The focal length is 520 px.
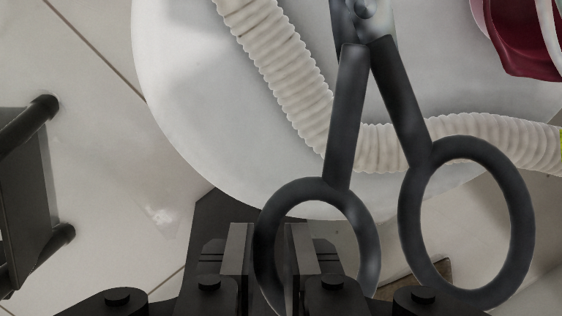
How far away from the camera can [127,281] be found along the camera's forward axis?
996 mm

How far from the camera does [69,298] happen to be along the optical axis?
100.1 cm

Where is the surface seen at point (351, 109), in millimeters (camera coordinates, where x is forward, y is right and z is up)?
(138, 19, 13)

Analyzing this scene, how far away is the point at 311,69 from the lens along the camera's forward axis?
40.8cm

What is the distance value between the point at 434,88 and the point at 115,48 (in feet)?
1.819

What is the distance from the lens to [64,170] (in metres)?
0.901

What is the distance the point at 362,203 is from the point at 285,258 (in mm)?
28

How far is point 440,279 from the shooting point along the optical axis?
0.515 ft

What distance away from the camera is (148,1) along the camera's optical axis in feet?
1.369

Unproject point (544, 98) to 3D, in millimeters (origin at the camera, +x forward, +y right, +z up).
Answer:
(465, 235, 53)

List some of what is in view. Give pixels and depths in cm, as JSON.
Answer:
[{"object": "scissors", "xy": [374, 24], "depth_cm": 13.3}]

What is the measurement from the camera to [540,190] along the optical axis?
985 mm

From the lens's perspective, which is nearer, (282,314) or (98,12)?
(282,314)

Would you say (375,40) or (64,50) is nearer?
(375,40)

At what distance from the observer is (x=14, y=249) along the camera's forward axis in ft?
2.406

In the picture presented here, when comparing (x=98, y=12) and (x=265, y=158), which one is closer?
(x=265, y=158)

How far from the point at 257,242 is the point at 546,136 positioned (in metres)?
0.376

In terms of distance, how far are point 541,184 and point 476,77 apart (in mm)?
627
